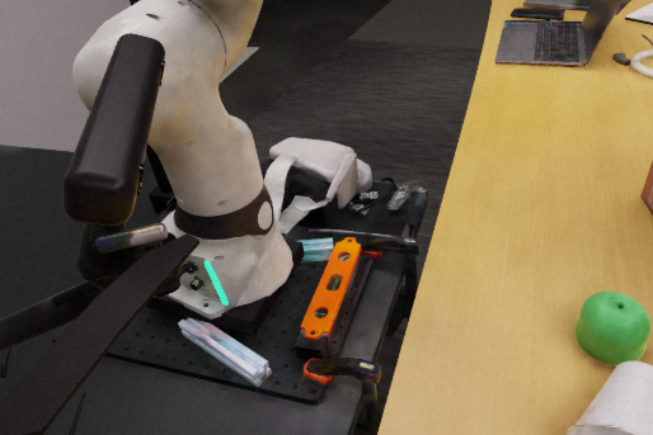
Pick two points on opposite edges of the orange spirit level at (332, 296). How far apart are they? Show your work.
Real size: about 4.5 cm
Endpoints: (315, 291), (345, 301)
Size in the image = sqrt((345 - 315)^2 + (301 - 291)^2) = 32 px
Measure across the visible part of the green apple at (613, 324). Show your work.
Real size: about 8.6 cm
Endpoints: (601, 362), (624, 294)
Size in the image = sqrt((624 - 601)^2 + (362 - 294)^2) = 72 px
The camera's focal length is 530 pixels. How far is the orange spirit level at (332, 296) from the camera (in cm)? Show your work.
Distance from the camera = focal length * real size / size in the image = 530 * 4.5 / 32 = 74.5 cm
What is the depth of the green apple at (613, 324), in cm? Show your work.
Distance from the camera = focal length * real size / size in the image = 530 * 8.6 / 72 = 63.3 cm
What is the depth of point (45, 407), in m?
0.269
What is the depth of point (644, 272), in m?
0.749
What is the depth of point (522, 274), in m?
0.766
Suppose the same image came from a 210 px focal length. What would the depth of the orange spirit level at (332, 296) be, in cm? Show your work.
Distance from the camera = focal length * real size / size in the image = 210 * 4.5 / 32 = 29.5 cm
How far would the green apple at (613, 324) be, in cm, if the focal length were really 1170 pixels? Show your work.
Distance from the camera = focal length * real size / size in the image = 1170 * 8.6 / 72 = 139.8 cm
